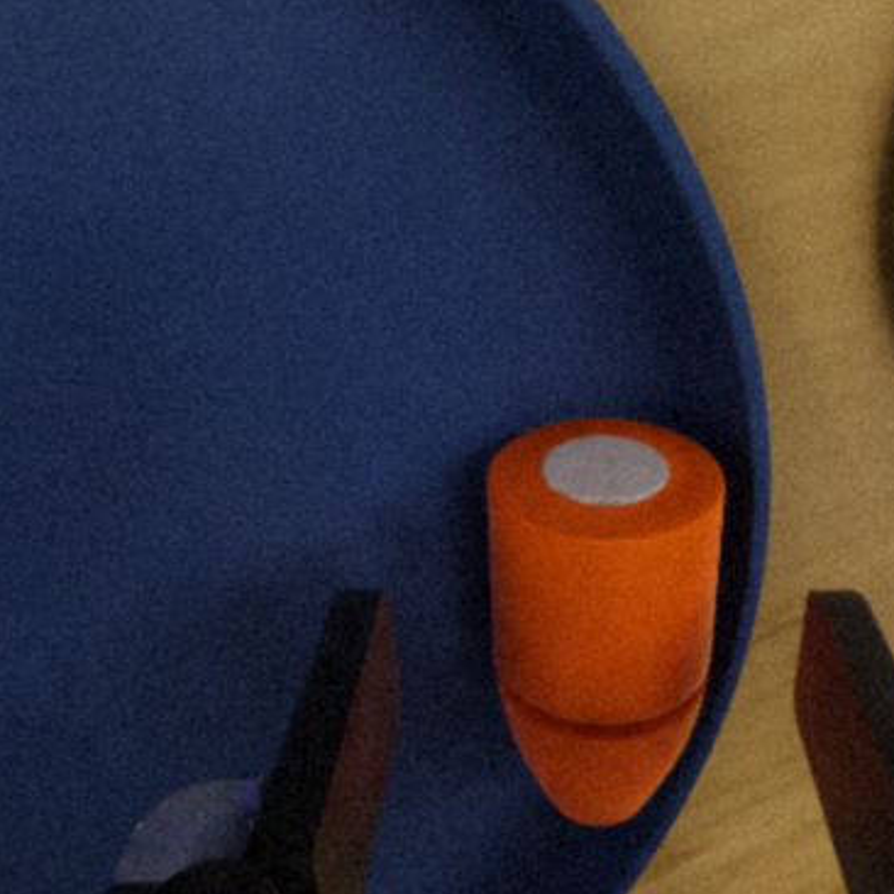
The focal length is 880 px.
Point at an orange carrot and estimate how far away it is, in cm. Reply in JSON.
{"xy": [580, 560], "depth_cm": 10.7}
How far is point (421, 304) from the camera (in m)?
0.119
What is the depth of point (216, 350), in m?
0.112
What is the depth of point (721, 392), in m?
0.128
